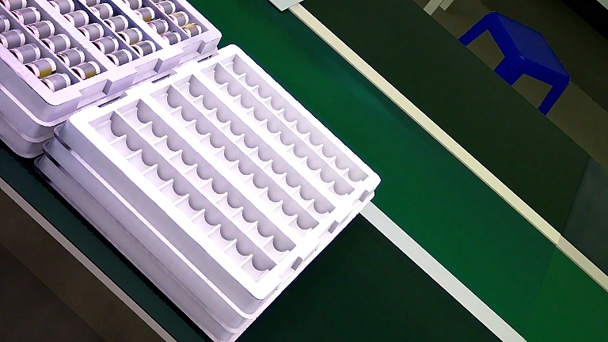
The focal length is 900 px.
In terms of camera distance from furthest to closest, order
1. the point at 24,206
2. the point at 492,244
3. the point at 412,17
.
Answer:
the point at 412,17
the point at 492,244
the point at 24,206

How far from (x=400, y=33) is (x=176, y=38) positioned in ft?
2.317

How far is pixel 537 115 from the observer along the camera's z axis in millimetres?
1829

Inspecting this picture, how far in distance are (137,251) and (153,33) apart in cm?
30.1

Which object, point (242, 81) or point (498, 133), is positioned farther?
point (498, 133)

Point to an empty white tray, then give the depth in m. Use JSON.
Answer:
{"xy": [243, 186], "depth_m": 0.960}

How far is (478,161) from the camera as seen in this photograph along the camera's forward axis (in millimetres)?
1517

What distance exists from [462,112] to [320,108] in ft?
1.274

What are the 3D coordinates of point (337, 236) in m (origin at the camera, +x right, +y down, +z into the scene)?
(0.042, 0.082, 1.128)

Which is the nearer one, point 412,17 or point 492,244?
point 492,244

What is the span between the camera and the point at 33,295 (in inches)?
68.84

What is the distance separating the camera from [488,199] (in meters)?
1.446

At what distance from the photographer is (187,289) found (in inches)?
34.37

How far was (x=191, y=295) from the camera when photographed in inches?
34.28

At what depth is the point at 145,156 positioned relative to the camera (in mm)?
924

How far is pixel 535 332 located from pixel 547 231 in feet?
0.915

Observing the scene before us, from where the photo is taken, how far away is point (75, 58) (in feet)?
3.129

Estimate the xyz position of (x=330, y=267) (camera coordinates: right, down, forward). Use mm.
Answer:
(32, 116, 1074)
